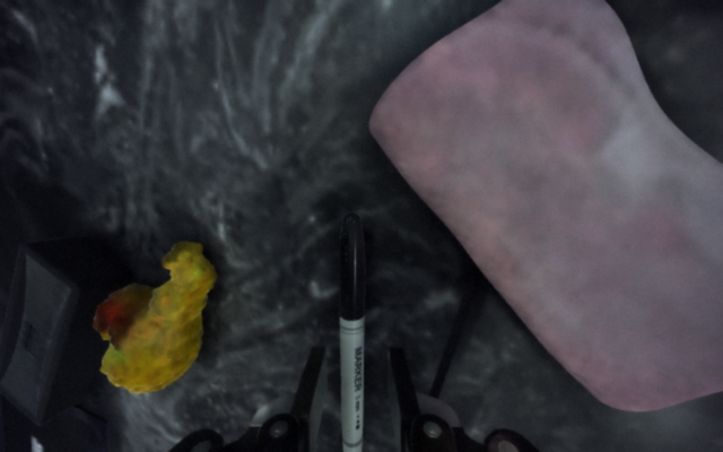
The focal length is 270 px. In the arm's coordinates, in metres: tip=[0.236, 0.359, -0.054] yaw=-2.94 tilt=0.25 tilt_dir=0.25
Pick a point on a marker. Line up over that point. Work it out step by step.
Marker: pixel (348, 373)
Spot straight below the gripper: (363, 351)
Error right in the picture ≈ -0.007 m
Error up in the picture ≈ -0.009 m
Picture right, in the arm's axes = (cos(yaw), sin(yaw)) = (cos(-2.94), sin(-2.94)) = (-0.980, -0.200)
Picture up, in the arm's axes = (-sin(yaw), cos(yaw)) = (0.200, -0.980)
Move = error right · picture right + error up · picture up = -0.007 · (-0.980, -0.200) + (-0.009) · (0.200, -0.980) = (0.005, 0.010) m
Goal = tip + move = (0.236, 0.359) + (0.005, 0.010) = (0.241, 0.369) m
Distance to move = √(0.005² + 0.010²) = 0.011 m
Lined up to begin with (within 0.02 m)? 0.011 < 0.02, so yes
